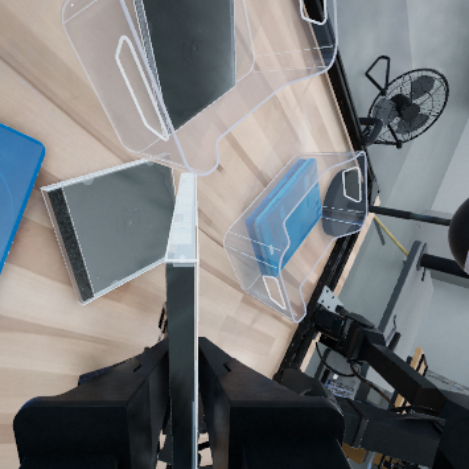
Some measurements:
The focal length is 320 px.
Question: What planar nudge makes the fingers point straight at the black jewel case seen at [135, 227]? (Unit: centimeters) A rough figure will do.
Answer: The move is 6 centimetres to the left and 0 centimetres up.

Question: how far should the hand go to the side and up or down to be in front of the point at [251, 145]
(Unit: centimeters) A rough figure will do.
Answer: I'd say 9 centimetres to the right and 9 centimetres up.

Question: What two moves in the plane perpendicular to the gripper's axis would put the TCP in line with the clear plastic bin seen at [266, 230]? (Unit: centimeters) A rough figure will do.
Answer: Aligning the claw with the clear plastic bin seen at [266, 230] in gripper coordinates takes 10 centimetres to the right and 2 centimetres down.

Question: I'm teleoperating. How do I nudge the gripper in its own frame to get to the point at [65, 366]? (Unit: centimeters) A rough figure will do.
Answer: The hand-frame displacement from the fingertips to the point at [65, 366] is 14 centimetres to the left, 14 centimetres down and 16 centimetres forward.

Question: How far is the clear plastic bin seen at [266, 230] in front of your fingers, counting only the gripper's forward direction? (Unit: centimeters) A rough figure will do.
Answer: Approximately 30 centimetres.

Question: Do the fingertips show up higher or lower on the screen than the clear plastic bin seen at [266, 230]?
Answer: In the picture, the fingertips appear lower than the clear plastic bin seen at [266, 230].

